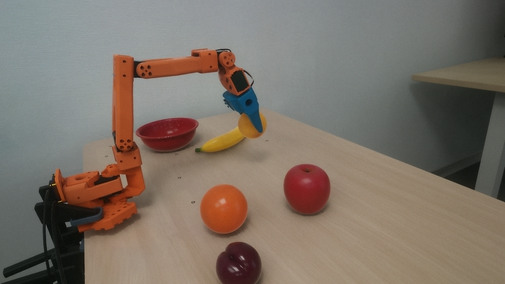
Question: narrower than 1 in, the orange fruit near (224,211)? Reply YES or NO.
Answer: NO

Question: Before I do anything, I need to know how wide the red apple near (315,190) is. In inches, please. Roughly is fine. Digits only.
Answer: 3

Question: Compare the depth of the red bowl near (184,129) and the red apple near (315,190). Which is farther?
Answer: red bowl

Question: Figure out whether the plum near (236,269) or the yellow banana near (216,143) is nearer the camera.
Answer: plum

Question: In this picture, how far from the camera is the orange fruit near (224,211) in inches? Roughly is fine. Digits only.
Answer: 17

